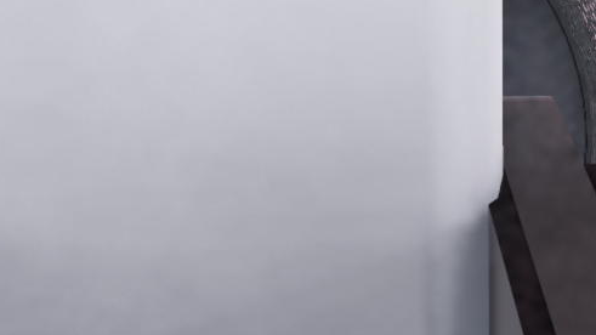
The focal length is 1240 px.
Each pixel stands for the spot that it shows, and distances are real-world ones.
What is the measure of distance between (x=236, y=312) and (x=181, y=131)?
0.011 metres

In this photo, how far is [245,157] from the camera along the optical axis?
0.069 metres

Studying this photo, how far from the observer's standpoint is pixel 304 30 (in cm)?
6.9

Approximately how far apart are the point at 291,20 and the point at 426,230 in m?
0.014

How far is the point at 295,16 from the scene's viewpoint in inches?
2.71

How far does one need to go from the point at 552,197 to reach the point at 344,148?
0.044 ft

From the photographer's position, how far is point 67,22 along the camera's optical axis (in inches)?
2.67

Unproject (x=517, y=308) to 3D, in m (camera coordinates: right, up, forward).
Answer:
(0.011, -0.007, 0.063)

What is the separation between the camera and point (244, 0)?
2.70 inches

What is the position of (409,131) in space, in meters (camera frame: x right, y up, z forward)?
(0.006, 0.002, 0.070)

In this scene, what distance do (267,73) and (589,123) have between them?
0.117 meters

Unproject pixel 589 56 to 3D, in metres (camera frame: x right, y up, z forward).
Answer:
(0.040, 0.015, 0.170)

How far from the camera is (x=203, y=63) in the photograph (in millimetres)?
69

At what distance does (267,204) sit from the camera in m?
0.069

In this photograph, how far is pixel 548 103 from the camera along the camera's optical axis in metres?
0.085

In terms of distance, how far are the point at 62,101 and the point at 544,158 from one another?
30mm

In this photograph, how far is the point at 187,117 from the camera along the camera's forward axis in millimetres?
69
